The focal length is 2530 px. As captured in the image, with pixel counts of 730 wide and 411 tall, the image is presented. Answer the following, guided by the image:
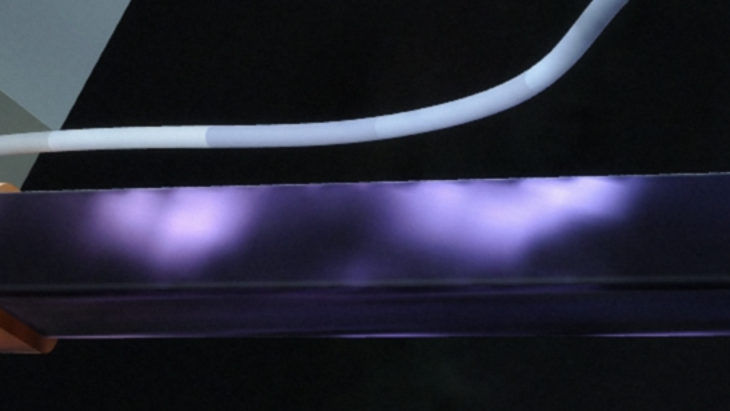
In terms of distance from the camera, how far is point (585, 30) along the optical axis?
359mm

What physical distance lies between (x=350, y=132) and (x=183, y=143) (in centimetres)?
3.7

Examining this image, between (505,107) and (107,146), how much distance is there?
0.09 metres

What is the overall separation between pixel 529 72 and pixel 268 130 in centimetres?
6.0

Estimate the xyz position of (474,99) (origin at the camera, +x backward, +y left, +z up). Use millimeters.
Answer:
(-393, -17, 17)

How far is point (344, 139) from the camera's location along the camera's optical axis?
412 mm

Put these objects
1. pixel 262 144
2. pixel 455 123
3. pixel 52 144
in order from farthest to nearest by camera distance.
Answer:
pixel 52 144 → pixel 262 144 → pixel 455 123

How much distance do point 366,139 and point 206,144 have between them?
0.04 metres

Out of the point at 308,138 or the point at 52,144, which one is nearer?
the point at 308,138

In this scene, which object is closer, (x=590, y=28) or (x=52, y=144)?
(x=590, y=28)

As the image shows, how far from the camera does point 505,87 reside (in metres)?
0.39

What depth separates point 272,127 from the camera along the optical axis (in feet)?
1.39

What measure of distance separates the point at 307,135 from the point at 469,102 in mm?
35

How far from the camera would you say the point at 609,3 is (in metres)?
0.35

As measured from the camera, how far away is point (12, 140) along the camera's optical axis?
0.46 metres

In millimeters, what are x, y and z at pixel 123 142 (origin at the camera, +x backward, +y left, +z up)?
(-443, 42, 11)

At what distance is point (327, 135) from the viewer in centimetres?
41.4

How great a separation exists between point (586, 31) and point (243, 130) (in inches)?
3.39

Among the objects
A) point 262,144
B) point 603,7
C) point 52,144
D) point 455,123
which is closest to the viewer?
point 603,7

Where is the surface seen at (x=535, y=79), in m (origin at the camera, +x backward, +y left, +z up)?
(-0.377, -0.026, 0.019)

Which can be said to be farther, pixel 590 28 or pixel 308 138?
pixel 308 138

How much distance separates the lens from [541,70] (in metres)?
0.38

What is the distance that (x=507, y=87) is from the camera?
0.39 meters
